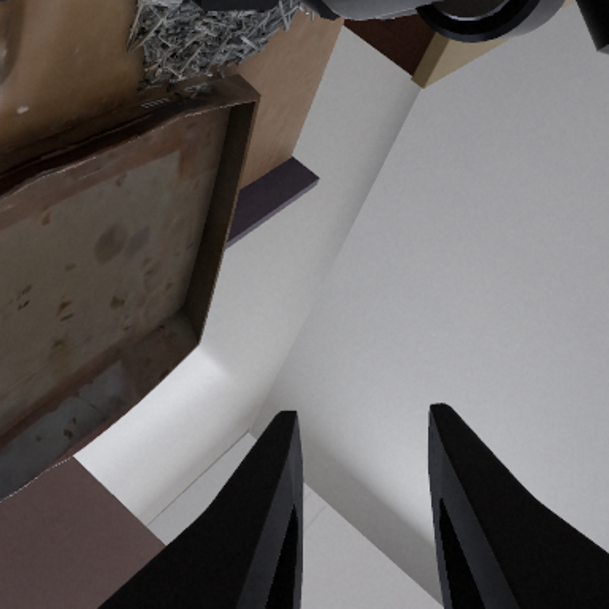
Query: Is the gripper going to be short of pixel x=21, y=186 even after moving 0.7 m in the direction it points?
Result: Nope
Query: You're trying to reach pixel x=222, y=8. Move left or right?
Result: left
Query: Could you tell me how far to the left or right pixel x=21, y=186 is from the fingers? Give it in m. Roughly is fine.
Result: left 0.22
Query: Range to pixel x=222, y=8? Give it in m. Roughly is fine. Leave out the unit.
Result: 0.33
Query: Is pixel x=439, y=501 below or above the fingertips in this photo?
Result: Below
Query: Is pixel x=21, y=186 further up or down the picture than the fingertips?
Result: Up
